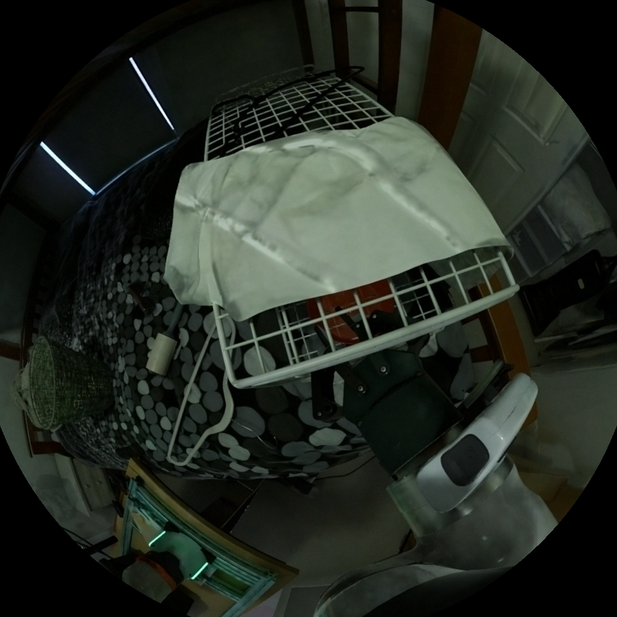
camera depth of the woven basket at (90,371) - 17 inches
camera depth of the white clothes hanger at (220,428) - 17 inches
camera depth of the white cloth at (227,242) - 7 inches
